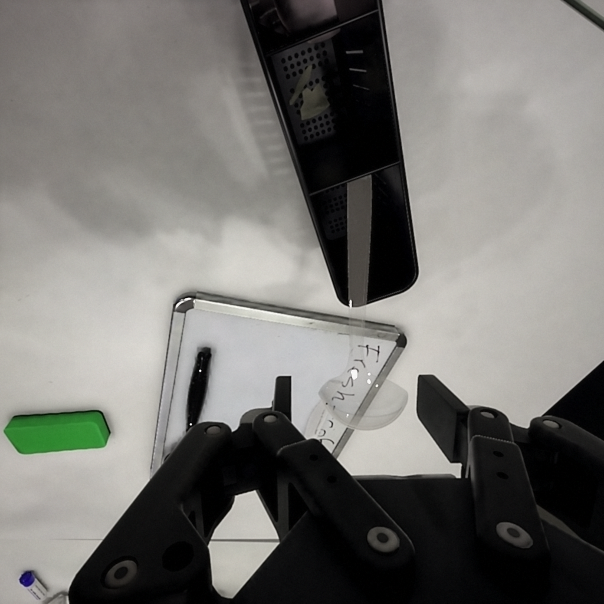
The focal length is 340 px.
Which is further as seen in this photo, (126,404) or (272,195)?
(126,404)

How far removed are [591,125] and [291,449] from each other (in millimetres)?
411

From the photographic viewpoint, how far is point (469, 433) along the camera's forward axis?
10.9cm

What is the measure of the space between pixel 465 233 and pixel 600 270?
0.682 feet

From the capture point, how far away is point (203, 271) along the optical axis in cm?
34.8

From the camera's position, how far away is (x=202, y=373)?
1.303 feet

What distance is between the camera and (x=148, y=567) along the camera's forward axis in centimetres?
6.3

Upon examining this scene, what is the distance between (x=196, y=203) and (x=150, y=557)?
0.943 ft

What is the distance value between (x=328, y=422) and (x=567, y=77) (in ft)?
1.53

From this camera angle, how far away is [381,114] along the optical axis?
0.656ft

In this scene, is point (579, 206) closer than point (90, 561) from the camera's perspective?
No

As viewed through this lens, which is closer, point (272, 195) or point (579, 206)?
point (272, 195)

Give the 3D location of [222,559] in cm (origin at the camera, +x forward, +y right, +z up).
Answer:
(75.5, -17.5, -56.9)

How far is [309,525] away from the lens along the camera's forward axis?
0.08 m

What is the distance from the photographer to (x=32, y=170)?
27.5cm

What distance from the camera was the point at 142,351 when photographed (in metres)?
0.40

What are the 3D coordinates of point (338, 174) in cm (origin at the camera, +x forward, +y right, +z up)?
(21.3, 2.3, 7.9)
